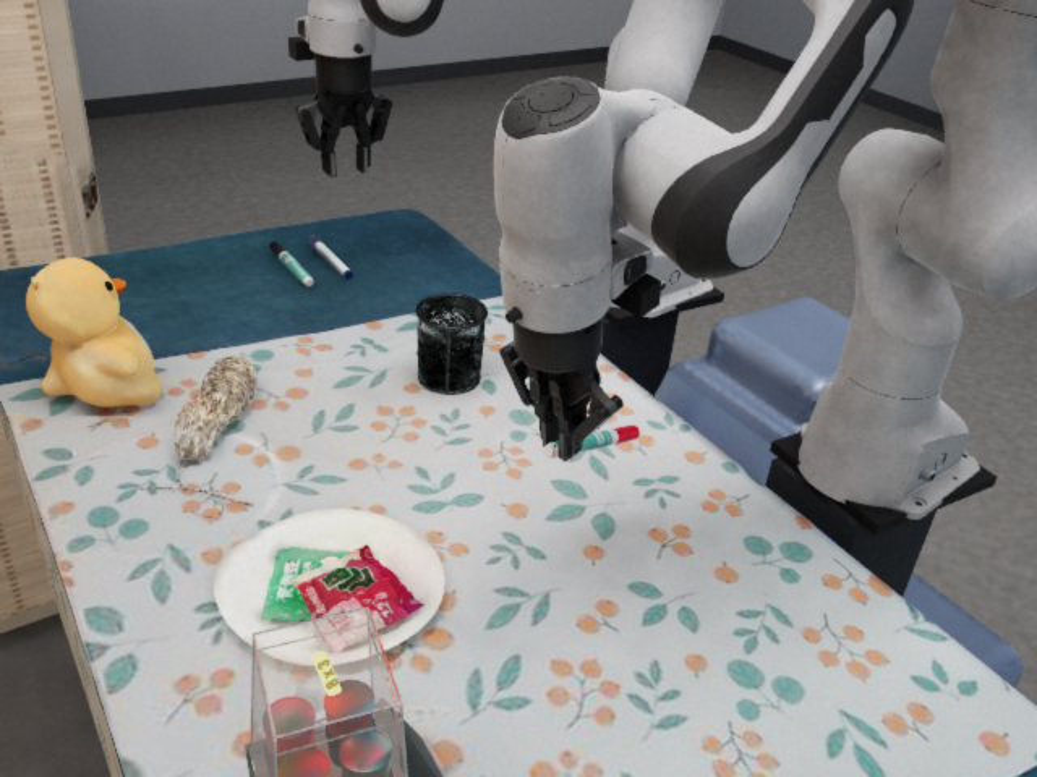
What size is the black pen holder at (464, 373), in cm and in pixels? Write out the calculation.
Actual span ≈ 13.1 cm
Edge pixels: (451, 293), (451, 394)
Apparent span = 394 − 293 = 101 px
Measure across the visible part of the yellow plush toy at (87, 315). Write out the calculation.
Actual span ≈ 17.4 cm
Edge pixels: (76, 257), (105, 406)
Apparent span = √((105 − 76)² + (406 − 257)²) = 152 px
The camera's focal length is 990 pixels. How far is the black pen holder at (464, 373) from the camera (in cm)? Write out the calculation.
Distance = focal length × actual span / apparent span = 990 × 13.1 / 101 = 128.4 cm
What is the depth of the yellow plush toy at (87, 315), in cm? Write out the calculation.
Distance = focal length × actual span / apparent span = 990 × 17.4 / 152 = 113.3 cm
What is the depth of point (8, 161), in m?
1.42
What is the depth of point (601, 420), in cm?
82.3
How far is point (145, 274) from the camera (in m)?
1.47
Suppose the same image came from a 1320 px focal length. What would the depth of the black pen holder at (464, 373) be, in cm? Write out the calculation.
Distance = focal length × actual span / apparent span = 1320 × 13.1 / 101 = 171.2 cm
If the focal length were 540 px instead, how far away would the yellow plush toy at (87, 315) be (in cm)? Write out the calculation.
Distance = focal length × actual span / apparent span = 540 × 17.4 / 152 = 61.8 cm
